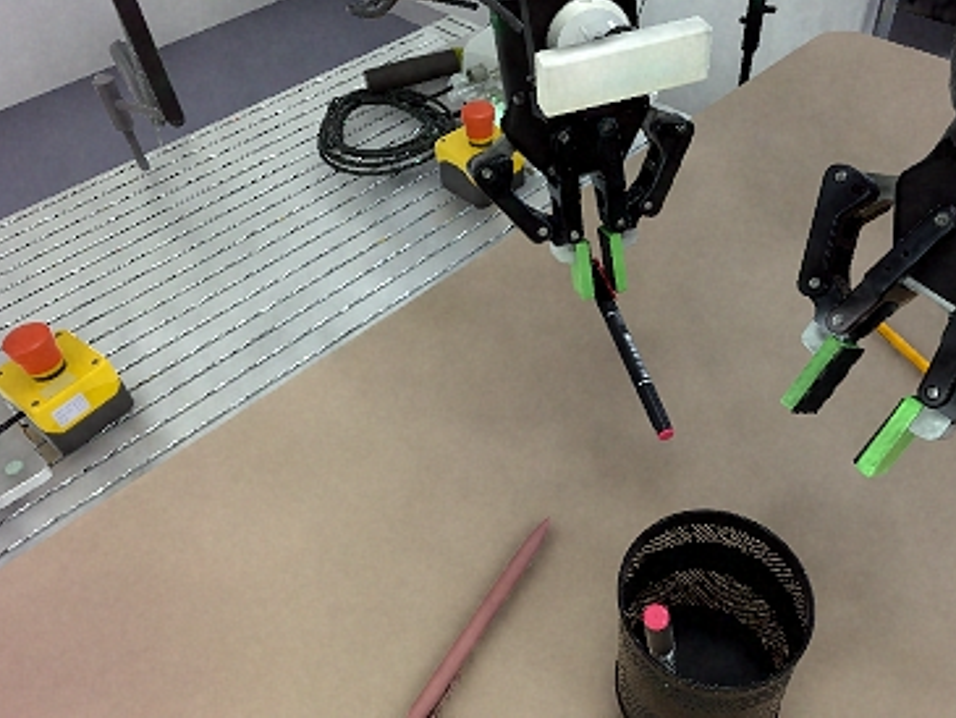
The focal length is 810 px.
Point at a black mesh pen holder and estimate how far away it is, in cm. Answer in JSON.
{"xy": [729, 682], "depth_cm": 41.2}
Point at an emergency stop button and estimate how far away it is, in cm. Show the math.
Location: (58, 370)
Edges: (8, 333), (104, 429)
Apparent size = √((104 - 8)² + (429 - 333)²) = 136 px
True size ≈ 11.2 cm
Distance = focal length · true size / apparent size = 810 · 11.2 / 136 = 66.7 cm
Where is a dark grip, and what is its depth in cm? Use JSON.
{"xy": [454, 64], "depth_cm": 108.2}
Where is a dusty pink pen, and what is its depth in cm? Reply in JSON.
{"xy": [525, 559], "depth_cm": 45.8}
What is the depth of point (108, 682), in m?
0.431
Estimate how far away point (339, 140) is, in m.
0.983
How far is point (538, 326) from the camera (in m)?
0.600
